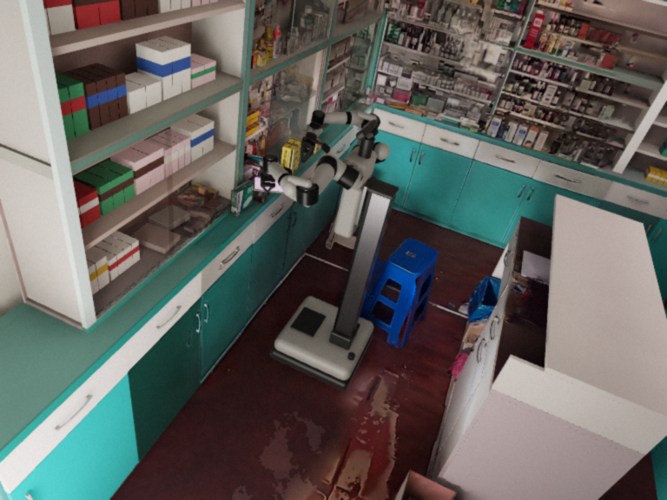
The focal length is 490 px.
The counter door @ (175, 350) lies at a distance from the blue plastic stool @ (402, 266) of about 5ft.
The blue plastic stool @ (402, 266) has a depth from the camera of 10ft.
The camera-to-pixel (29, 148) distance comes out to 4ft.
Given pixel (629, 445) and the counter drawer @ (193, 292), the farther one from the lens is the counter drawer @ (193, 292).
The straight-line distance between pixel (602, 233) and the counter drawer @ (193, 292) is 7ft.
